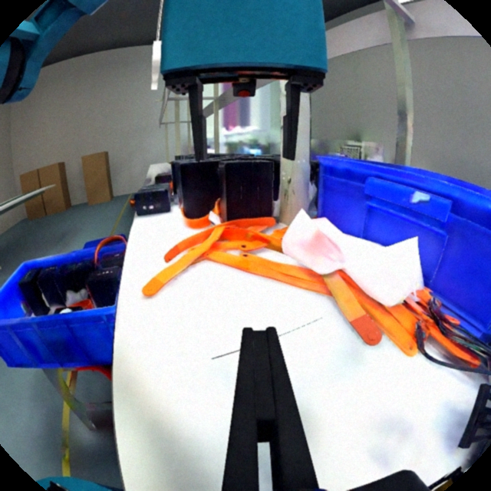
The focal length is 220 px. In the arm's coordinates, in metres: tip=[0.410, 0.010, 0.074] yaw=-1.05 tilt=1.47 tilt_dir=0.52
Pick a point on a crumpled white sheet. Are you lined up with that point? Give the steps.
Crumpled white sheet: pixel (395, 275)
Going straight down, the gripper lands at: (253, 416)
Error right in the image ≈ 0.162 m
Error up in the image ≈ 0.106 m
Image right, in the arm's axes = (cos(yaw), sin(yaw)) = (cos(-1.05), sin(-1.05)) = (0.498, -0.867)
Image up, in the arm's axes = (-sin(yaw), cos(yaw)) = (0.867, 0.498)
Move = error right × image right + error up × image up = 0.162 × (0.498, -0.867) + 0.106 × (0.867, 0.498) = (0.173, -0.088) m
Goal = tip + move = (0.410, 0.010) + (0.173, -0.088) = (0.583, -0.078) m
Length of the move = √(0.173² + (-0.088)²) = 0.194 m
Lined up (within 0.02 m)? 0.194 ≥ 0.02, so no
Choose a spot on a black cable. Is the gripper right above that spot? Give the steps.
Black cable: pixel (435, 310)
Going straight down, the gripper lands at: (253, 416)
Error right in the image ≈ 0.202 m
Error up in the image ≈ 0.058 m
Image right, in the arm's axes = (cos(yaw), sin(yaw)) = (cos(-1.05), sin(-1.05)) = (0.498, -0.867)
Image up, in the arm's axes = (-sin(yaw), cos(yaw)) = (0.867, 0.498)
Move = error right × image right + error up × image up = 0.202 × (0.498, -0.867) + 0.058 × (0.867, 0.498) = (0.151, -0.146) m
Goal = tip + move = (0.410, 0.010) + (0.151, -0.146) = (0.561, -0.136) m
Length of the move = √(0.151² + (-0.146)²) = 0.210 m
Lined up (within 0.02 m)? 0.210 ≥ 0.02, so no
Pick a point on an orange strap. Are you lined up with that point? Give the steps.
Orange strap: pixel (347, 309)
Going straight down, the gripper lands at: (253, 416)
Error right in the image ≈ 0.108 m
Error up in the image ≈ 0.106 m
Image right, in the arm's axes = (cos(yaw), sin(yaw)) = (cos(-1.05), sin(-1.05)) = (0.498, -0.867)
Image up, in the arm's axes = (-sin(yaw), cos(yaw)) = (0.867, 0.498)
Move = error right × image right + error up × image up = 0.108 × (0.498, -0.867) + 0.106 × (0.867, 0.498) = (0.146, -0.041) m
Goal = tip + move = (0.410, 0.010) + (0.146, -0.041) = (0.556, -0.031) m
Length of the move = √(0.146² + (-0.041)²) = 0.152 m
Lined up (within 0.02 m)? 0.152 ≥ 0.02, so no
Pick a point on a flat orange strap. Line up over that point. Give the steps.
Flat orange strap: pixel (241, 264)
Going straight down, the gripper lands at: (253, 416)
Error right in the image ≈ -0.012 m
Error up in the image ≈ 0.222 m
Image right, in the arm's axes = (cos(yaw), sin(yaw)) = (cos(-1.05), sin(-1.05)) = (0.498, -0.867)
Image up, in the arm's axes = (-sin(yaw), cos(yaw)) = (0.867, 0.498)
Move = error right × image right + error up × image up = -0.012 × (0.498, -0.867) + 0.222 × (0.867, 0.498) = (0.186, 0.121) m
Goal = tip + move = (0.410, 0.010) + (0.186, 0.121) = (0.596, 0.131) m
Length of the move = √(0.186² + 0.121²) = 0.222 m
Lined up before the move (within 0.02 m)? 0.222 ≥ 0.02, so no
